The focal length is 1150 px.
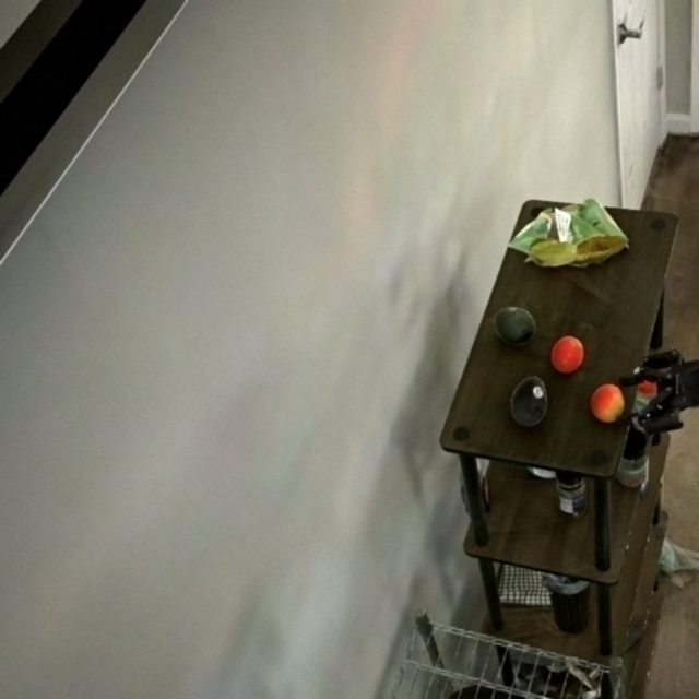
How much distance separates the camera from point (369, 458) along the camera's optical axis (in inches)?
77.60

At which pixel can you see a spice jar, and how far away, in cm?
[629,468], 215.3 cm

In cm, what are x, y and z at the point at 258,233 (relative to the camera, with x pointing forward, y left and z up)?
(148.6, 11.7, 15.0)

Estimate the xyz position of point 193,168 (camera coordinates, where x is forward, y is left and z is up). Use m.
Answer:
(1.320, 0.178, 0.207)

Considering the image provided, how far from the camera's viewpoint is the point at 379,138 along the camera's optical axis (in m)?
1.821

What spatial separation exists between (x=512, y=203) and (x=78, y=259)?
160.6cm

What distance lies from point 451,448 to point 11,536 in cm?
94.9

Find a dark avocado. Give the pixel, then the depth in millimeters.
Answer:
(534, 400), 1866 millimeters

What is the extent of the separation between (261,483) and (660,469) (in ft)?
4.330

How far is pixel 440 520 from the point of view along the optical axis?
7.899 feet

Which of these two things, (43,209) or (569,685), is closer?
(43,209)

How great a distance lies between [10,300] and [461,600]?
70.73 inches

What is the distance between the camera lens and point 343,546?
1913mm

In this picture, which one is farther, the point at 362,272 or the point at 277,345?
the point at 362,272

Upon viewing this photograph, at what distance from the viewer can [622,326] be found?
2.008 m

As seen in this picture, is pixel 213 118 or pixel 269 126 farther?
pixel 269 126

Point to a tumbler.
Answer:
[570,616]

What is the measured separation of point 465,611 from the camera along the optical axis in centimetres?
269.2

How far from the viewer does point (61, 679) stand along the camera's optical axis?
1.206 meters

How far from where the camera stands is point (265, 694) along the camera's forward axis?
1.700 m
